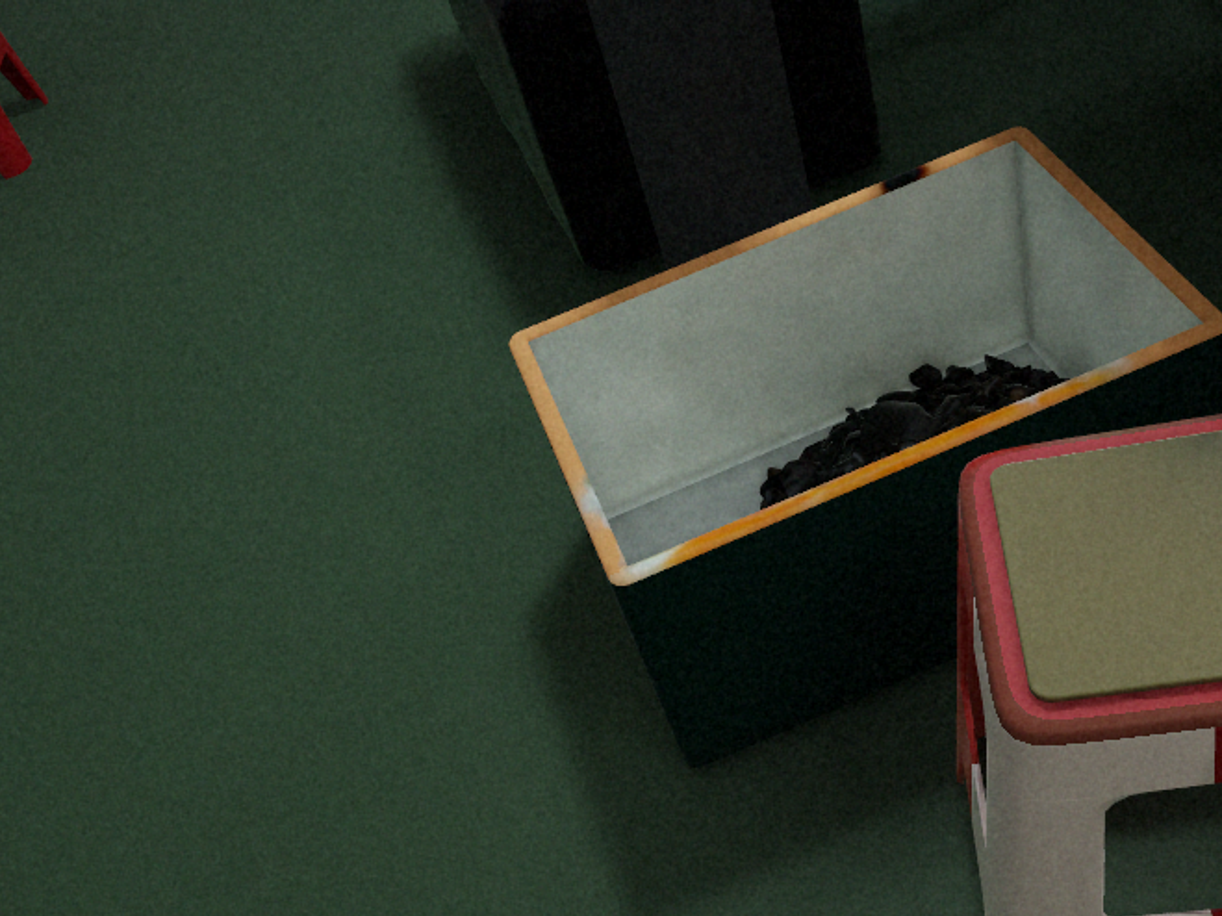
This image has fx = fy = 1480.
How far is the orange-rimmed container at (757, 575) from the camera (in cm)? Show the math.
Physical size ~ 63.9 cm
Edge pixels: (597, 555), (1203, 296)
Size in the image = sqrt((1203 - 597)**2 + (555 - 296)**2) = 659 px
Depth = focal length * physical size / size in the image = 1480 * 63.9 / 659 = 143.5 cm
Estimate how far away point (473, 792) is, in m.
1.652
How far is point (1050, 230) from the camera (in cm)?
168.3
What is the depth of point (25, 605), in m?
2.051
